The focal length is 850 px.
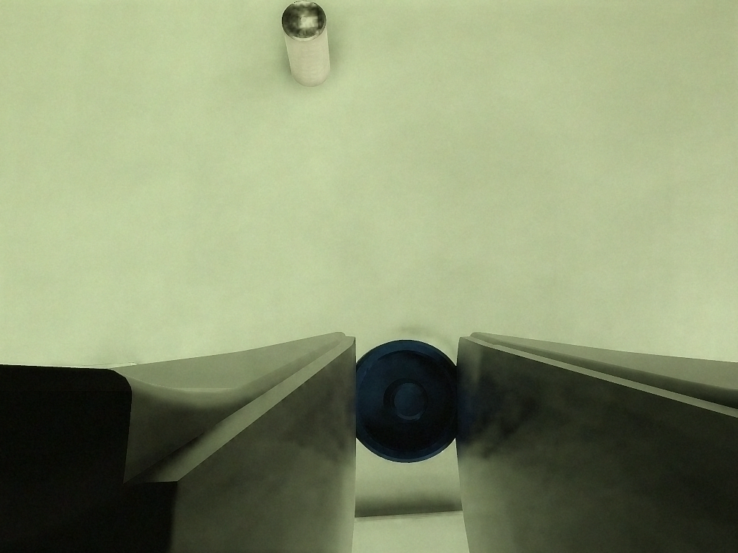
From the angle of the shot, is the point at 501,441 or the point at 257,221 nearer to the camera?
the point at 501,441

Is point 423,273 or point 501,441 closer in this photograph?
point 501,441

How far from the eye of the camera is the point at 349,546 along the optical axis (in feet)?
0.26

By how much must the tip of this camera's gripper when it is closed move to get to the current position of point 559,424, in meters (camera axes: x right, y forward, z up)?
(0.007, -0.045, 0.002)

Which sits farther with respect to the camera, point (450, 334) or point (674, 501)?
point (450, 334)

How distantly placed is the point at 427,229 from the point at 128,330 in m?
0.06

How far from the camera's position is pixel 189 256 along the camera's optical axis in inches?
6.21

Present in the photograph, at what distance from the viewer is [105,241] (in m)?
0.16

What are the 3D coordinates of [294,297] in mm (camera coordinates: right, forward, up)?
(-14, 156, -4)

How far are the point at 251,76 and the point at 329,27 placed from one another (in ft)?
0.06

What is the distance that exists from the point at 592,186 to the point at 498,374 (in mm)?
104

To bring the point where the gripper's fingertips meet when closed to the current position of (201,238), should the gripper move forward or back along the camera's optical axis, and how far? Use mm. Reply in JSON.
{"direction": "forward", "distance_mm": 65}

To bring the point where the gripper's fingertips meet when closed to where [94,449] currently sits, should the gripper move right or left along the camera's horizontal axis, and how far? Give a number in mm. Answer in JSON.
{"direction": "left", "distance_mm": 17}

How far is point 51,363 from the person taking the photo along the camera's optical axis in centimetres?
15.3

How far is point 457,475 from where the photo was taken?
15.0cm

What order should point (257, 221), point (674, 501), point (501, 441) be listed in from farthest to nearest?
1. point (257, 221)
2. point (501, 441)
3. point (674, 501)

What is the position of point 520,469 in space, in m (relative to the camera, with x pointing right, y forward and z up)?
(0.010, 0.058, -0.013)

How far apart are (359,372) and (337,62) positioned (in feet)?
0.30

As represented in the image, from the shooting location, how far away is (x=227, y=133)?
16.3 cm

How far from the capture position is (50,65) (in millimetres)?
166

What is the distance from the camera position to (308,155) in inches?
6.37

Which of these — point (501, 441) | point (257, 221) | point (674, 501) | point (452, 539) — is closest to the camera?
point (674, 501)

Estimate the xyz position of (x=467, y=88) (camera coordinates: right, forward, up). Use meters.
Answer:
(0.019, 0.165, 0.036)

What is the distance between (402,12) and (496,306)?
2.41 inches

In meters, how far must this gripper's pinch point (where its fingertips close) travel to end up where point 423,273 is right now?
0.07

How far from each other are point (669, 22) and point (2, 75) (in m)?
0.13

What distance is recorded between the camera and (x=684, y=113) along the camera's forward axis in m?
0.16
